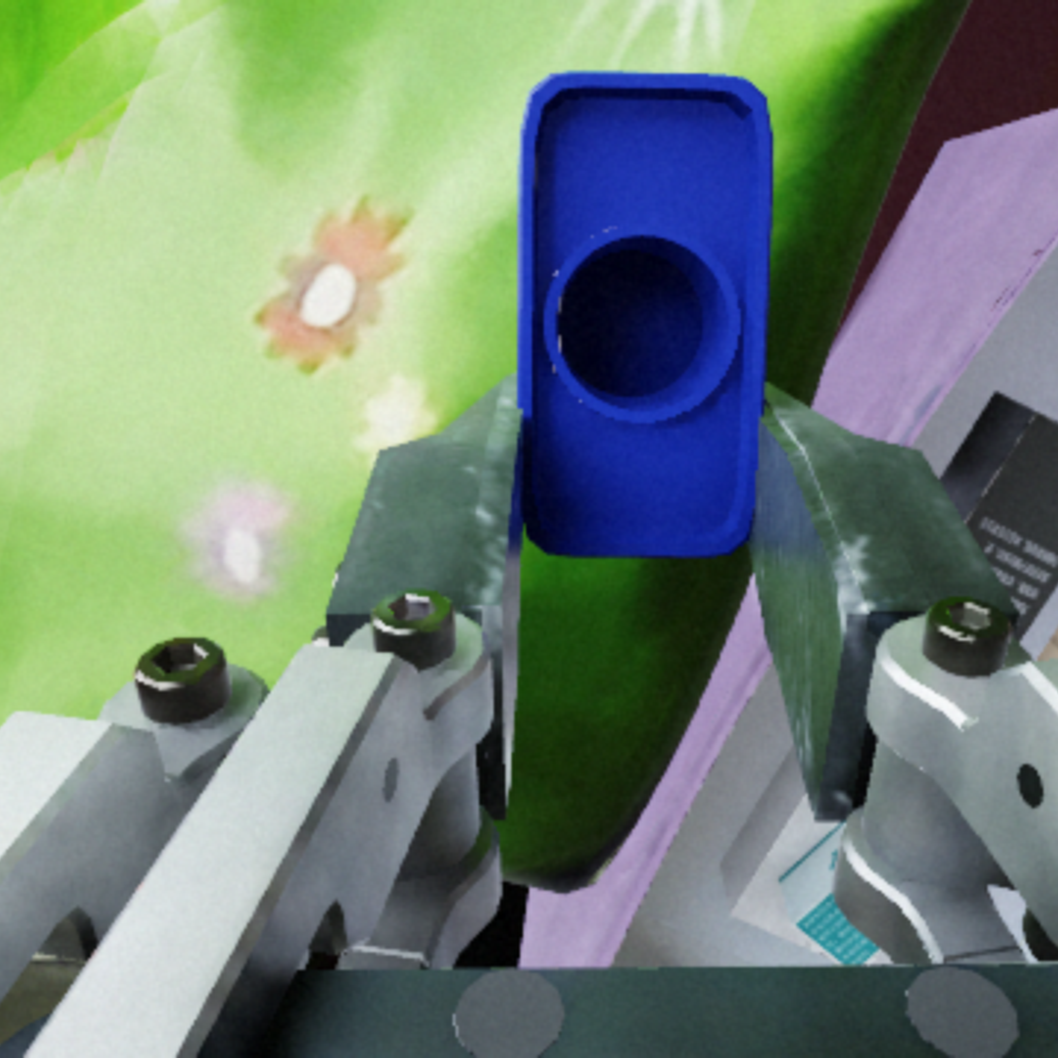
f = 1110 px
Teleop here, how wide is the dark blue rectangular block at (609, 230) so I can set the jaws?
The physical width of the dark blue rectangular block at (609, 230) comes out to 2.5 centimetres.
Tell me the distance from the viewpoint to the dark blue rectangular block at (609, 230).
The camera is separated from the dark blue rectangular block at (609, 230) by 11.2 centimetres.
